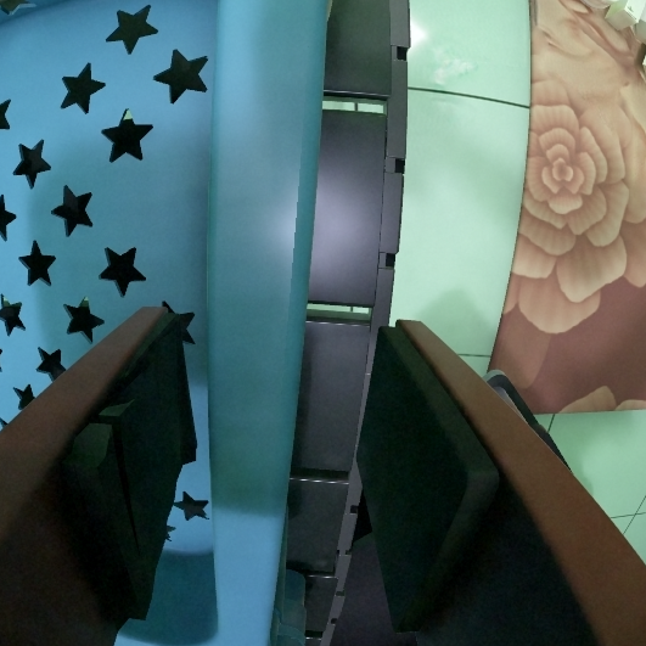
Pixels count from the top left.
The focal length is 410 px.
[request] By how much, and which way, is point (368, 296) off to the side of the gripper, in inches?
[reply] Roughly 1.0 inches to the right for point (368, 296).
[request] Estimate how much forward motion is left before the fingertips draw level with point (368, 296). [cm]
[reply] Estimated 5.5 centimetres.
